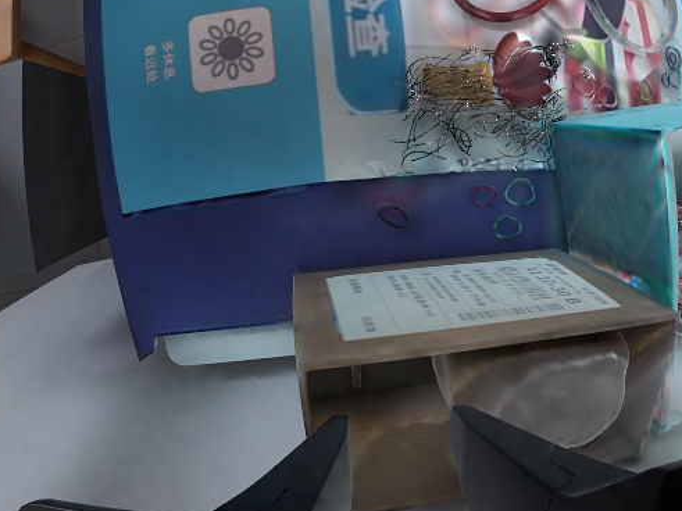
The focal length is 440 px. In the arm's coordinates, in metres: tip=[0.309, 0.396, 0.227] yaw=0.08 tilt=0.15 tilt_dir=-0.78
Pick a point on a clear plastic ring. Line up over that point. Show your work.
Clear plastic ring: pixel (649, 15)
Spot straight below the gripper: (342, 267)
Error right in the picture ~ 0.231 m
Error up in the picture ~ 0.170 m
Picture right, in the arm's axes = (cos(yaw), sin(yaw)) = (cos(0.08), sin(0.08)) = (0.997, 0.080)
Picture up, in the arm's axes = (-sin(yaw), cos(yaw)) = (-0.080, 0.997)
Move = error right * picture right + error up * picture up = 0.231 * (0.997, 0.080) + 0.170 * (-0.080, 0.997) = (0.217, 0.188) m
Target = tip + move = (0.309, 0.396) + (0.217, 0.188) = (0.526, 0.584) m
Distance to move = sqrt(0.217**2 + 0.188**2) = 0.287 m
Lined up before the move (within 0.02 m)? 0.287 >= 0.02, so no
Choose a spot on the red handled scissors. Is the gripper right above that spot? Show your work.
Red handled scissors: pixel (511, 18)
Spot straight below the gripper: (342, 267)
Error right in the picture ~ 0.110 m
Error up in the picture ~ 0.147 m
Picture right, in the arm's axes = (cos(yaw), sin(yaw)) = (cos(0.08), sin(0.08)) = (0.997, 0.080)
Picture up, in the arm's axes = (-sin(yaw), cos(yaw)) = (-0.080, 0.997)
Move = error right * picture right + error up * picture up = 0.110 * (0.997, 0.080) + 0.147 * (-0.080, 0.997) = (0.098, 0.155) m
Target = tip + move = (0.309, 0.396) + (0.098, 0.155) = (0.407, 0.551) m
Distance to move = sqrt(0.098**2 + 0.155**2) = 0.183 m
Lined up (within 0.02 m)? 0.183 >= 0.02, so no
